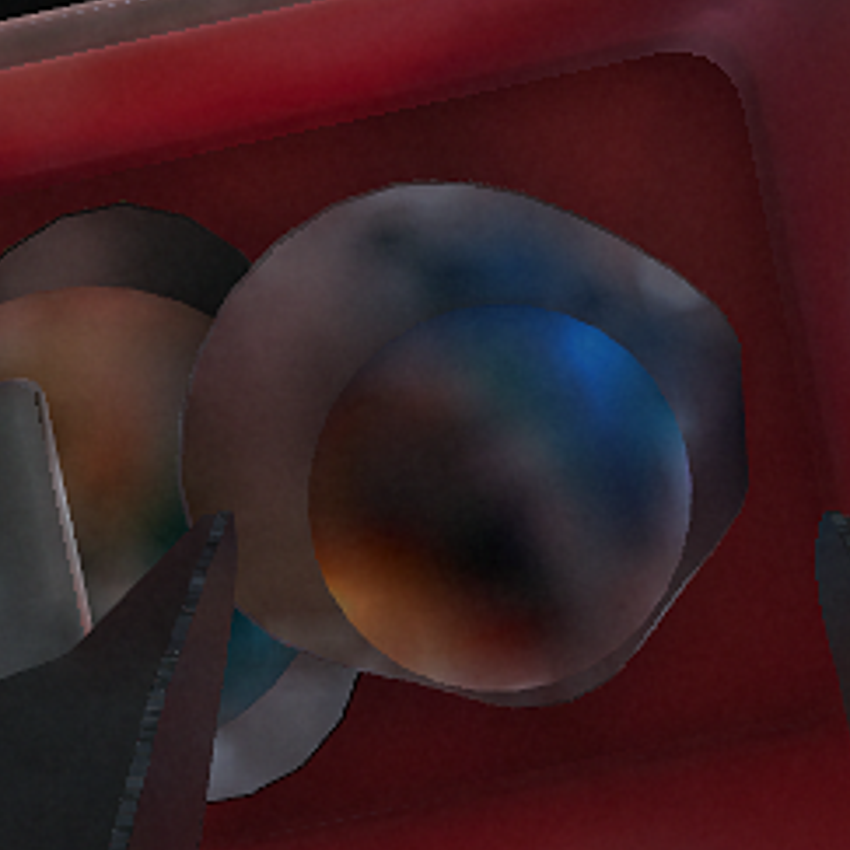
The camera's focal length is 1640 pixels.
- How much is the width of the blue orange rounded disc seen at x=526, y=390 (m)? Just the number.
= 0.066
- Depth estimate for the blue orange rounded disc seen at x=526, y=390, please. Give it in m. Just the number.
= 0.187
